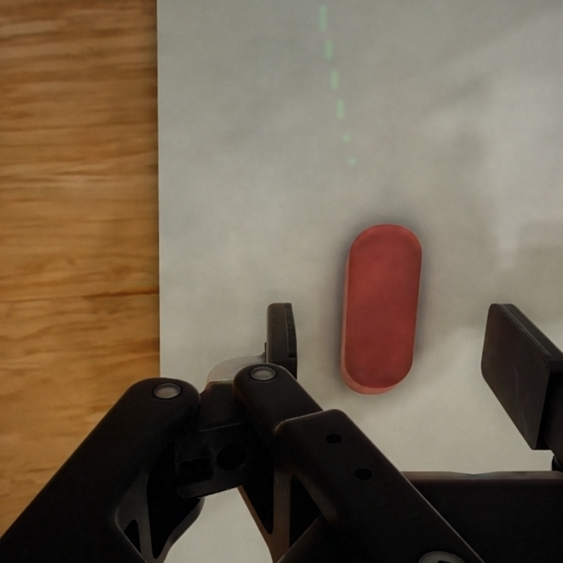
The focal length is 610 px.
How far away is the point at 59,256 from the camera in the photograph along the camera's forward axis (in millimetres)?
215

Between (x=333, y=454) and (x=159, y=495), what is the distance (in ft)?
0.147

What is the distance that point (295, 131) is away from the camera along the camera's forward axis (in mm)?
173

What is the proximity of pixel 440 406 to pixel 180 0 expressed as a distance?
0.147 metres

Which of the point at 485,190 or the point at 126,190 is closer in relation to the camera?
the point at 485,190

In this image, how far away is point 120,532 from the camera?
0.264ft

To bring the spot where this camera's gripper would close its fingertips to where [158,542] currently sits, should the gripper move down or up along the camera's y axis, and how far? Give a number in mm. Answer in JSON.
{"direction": "down", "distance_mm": 32}

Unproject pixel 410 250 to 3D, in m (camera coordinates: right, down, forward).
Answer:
(0.037, -0.009, 0.173)

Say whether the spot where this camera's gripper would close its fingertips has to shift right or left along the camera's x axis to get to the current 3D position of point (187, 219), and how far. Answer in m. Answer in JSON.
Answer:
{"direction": "left", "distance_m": 0.057}

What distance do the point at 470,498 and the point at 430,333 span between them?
0.354 ft

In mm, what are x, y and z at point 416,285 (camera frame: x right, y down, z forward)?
(39, 1, 177)

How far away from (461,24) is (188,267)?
10.3 cm

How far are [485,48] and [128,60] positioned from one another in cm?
10.8

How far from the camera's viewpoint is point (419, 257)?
174mm

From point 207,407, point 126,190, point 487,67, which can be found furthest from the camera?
point 126,190

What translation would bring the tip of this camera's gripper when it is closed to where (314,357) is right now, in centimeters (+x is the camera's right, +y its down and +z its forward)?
(-1.8, 1.0, 2.7)

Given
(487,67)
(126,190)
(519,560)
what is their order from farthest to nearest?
(126,190) > (487,67) > (519,560)

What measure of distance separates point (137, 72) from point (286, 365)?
11.8 cm

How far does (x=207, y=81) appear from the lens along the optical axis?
0.551ft

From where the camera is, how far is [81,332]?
22.5cm

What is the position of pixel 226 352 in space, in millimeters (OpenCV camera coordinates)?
(-18, 23, 195)

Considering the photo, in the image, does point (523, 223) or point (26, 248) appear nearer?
point (523, 223)

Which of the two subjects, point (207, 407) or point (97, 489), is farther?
point (207, 407)

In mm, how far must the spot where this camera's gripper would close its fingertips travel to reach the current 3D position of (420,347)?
31

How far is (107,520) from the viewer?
0.269 ft

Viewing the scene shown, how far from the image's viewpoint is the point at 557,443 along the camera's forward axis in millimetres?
127

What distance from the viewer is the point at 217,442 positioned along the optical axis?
4.46 inches
